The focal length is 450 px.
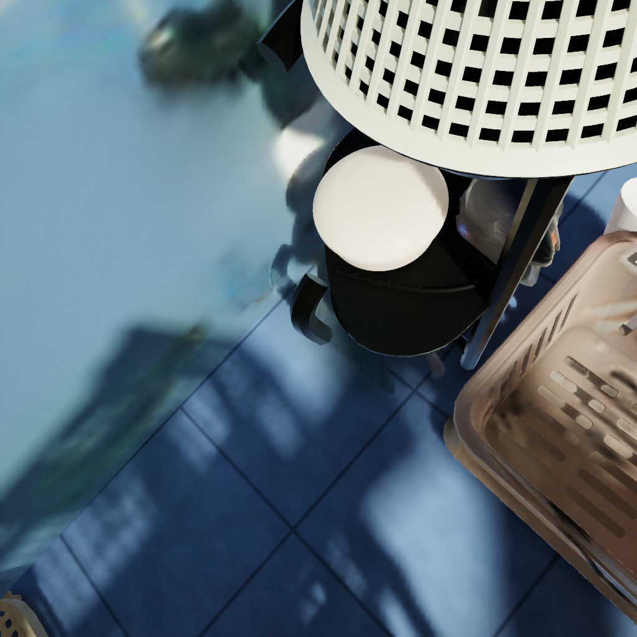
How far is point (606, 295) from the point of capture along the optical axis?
412 mm

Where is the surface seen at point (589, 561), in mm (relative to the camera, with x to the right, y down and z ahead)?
(185, 166, 305)

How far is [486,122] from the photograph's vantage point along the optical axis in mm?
156

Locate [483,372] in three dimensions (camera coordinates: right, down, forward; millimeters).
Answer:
(127, 41, 343)

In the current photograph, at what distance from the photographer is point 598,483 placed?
438mm

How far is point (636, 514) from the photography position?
423 millimetres

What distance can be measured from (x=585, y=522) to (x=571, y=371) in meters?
0.140

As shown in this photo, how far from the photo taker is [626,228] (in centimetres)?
37.1

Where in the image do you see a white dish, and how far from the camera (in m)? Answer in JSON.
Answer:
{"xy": [367, 228], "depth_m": 0.314}

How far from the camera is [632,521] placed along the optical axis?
1.304ft

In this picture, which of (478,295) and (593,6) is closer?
(593,6)

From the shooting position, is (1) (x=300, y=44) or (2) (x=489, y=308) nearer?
(1) (x=300, y=44)

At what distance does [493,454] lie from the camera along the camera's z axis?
1.058 ft

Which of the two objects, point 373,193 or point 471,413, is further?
point 471,413

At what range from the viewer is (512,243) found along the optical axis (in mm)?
243

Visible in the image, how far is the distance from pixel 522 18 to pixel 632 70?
0.073m

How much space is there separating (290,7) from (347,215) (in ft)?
0.438

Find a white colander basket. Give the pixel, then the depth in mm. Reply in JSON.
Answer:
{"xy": [499, 163], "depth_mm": 160}

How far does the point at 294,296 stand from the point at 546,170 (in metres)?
0.265
